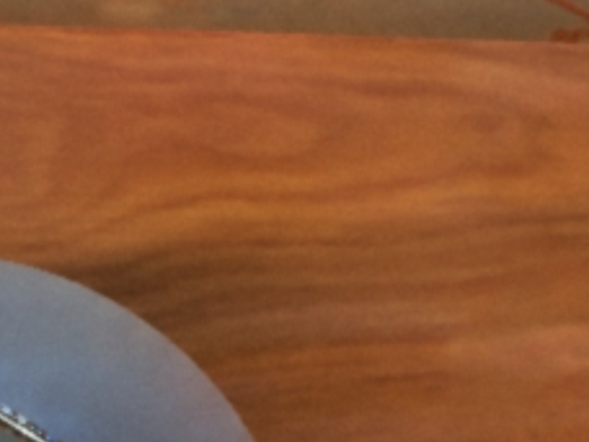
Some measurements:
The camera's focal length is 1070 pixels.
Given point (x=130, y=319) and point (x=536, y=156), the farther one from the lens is point (x=536, y=156).
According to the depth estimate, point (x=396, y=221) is 28.3 centimetres from the camera.
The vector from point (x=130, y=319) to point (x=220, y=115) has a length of 14.1 centimetres.
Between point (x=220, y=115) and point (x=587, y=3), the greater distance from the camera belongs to point (x=587, y=3).
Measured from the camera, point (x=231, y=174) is 27.8 centimetres away.
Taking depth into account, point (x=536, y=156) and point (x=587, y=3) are 7.9 centimetres apart.
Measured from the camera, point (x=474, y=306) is 27.8 centimetres away.
